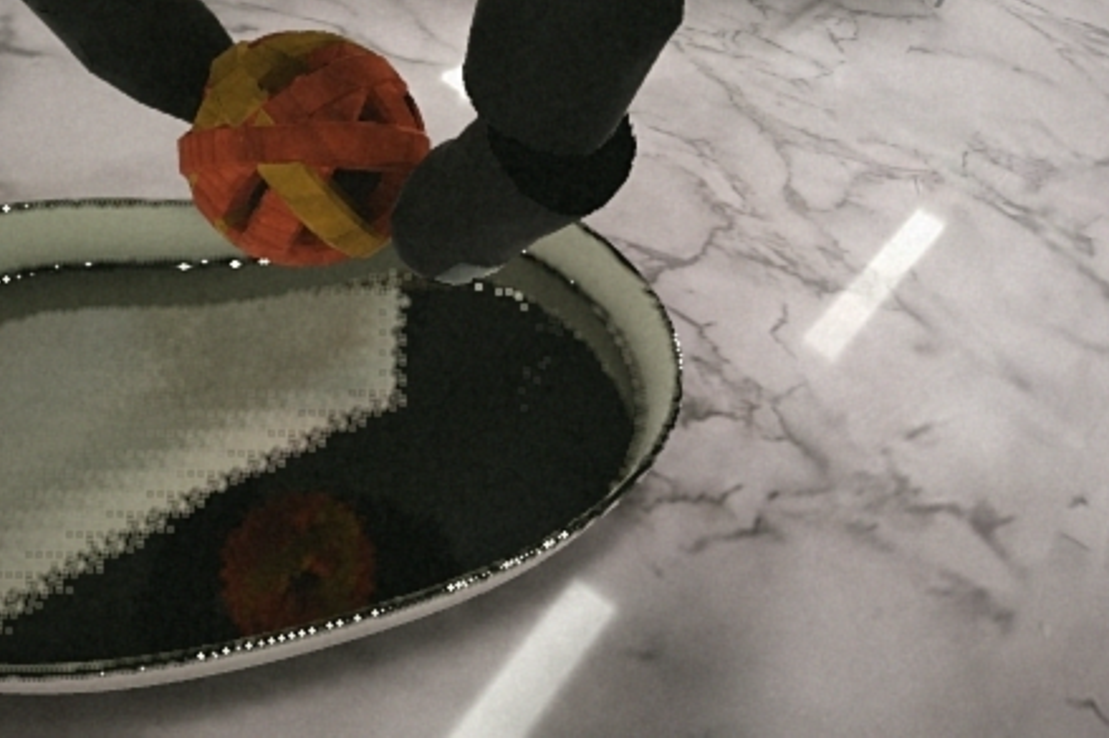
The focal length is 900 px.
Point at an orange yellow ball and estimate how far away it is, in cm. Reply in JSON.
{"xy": [286, 180], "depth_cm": 14.0}
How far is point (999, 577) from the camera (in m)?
0.23
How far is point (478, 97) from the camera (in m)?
0.12
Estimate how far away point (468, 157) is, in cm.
12.4
